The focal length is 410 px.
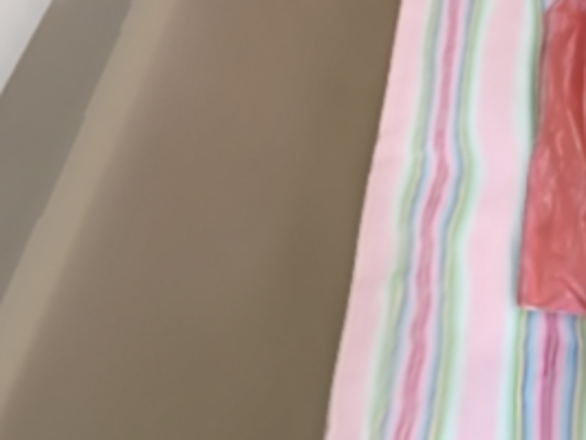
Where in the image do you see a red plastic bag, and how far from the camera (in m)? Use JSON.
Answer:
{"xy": [558, 133], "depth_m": 0.500}

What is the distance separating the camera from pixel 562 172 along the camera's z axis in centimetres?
49.7

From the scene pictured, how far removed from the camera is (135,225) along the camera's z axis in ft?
1.439

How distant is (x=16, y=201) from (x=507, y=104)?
0.558 metres

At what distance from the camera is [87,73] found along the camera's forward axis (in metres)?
0.422

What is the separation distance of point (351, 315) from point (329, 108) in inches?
11.75

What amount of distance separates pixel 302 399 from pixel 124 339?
25.3cm

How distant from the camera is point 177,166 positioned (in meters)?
0.453

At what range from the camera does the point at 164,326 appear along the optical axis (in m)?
0.473

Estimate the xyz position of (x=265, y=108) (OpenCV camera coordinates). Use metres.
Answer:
(-0.024, -0.136, 0.509)

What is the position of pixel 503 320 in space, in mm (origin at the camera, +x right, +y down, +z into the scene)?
(281, 133, 534)

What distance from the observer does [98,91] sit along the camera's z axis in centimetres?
41.5

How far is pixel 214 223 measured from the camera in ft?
1.606

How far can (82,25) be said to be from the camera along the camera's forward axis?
44.1 centimetres
